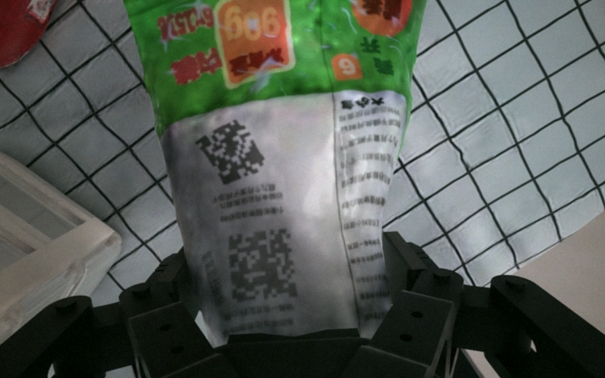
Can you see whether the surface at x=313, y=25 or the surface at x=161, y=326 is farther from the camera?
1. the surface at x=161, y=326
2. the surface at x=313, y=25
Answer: 2. the surface at x=313, y=25
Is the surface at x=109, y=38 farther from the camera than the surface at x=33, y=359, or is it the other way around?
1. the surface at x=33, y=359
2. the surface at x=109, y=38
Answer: 2. the surface at x=109, y=38
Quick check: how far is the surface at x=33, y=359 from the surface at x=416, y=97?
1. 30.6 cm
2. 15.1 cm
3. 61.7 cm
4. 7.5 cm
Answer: 1. 30.6 cm
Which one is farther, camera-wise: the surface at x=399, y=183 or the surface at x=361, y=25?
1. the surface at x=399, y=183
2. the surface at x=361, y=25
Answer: 1. the surface at x=399, y=183
